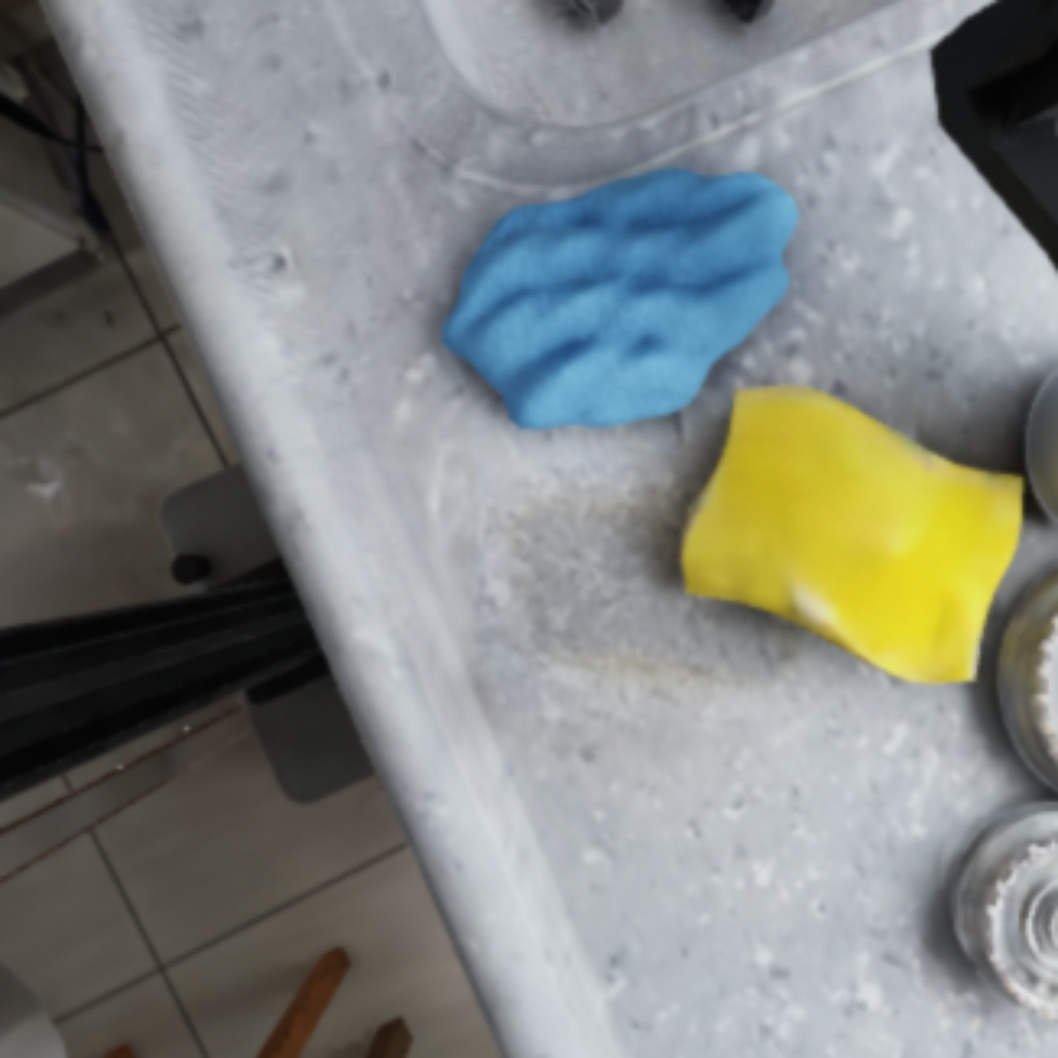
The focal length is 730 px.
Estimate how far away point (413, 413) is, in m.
0.257
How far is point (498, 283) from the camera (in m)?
0.237
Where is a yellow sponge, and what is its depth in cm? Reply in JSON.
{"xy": [790, 540], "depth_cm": 23.0}
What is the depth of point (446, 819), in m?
0.246
